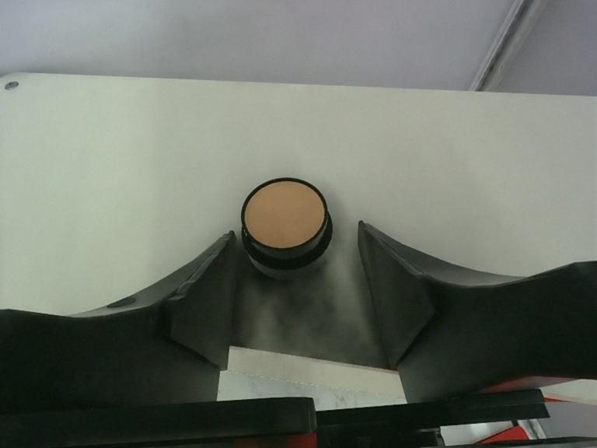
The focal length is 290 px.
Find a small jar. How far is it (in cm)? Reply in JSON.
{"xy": [286, 246], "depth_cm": 12.5}
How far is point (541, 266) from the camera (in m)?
0.14
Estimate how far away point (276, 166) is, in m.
0.19
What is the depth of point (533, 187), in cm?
16.8
